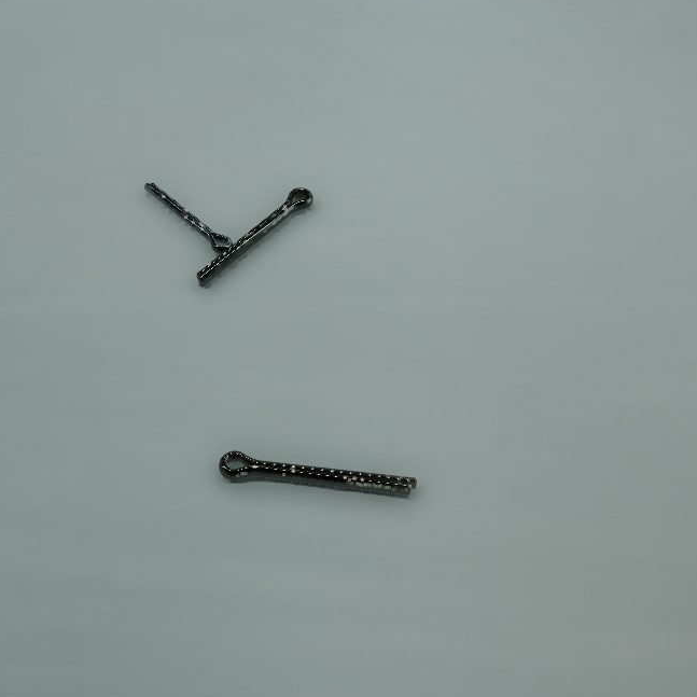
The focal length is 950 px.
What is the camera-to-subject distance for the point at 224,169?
1.096 ft

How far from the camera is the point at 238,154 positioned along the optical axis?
1.113 feet

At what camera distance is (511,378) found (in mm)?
284

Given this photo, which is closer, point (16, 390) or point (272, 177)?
point (16, 390)

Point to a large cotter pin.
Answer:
[303,471]

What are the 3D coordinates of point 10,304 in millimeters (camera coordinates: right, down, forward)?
(-105, -14, 292)

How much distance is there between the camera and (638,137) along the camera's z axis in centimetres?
35.5

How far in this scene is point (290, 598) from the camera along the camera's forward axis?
238mm

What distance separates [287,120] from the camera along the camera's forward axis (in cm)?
35.2

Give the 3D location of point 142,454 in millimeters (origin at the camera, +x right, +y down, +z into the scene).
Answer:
(-57, 29, 262)

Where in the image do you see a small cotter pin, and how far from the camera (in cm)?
(209, 235), 31.0 cm

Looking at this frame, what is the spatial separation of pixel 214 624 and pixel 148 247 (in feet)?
0.431

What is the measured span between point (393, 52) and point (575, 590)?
0.755 feet

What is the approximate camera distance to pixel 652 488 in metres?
0.263

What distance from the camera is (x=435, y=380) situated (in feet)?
0.926

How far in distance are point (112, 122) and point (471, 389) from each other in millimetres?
169

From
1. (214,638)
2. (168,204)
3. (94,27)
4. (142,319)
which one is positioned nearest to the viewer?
(214,638)

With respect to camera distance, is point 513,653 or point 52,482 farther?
point 52,482

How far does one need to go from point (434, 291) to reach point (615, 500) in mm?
87
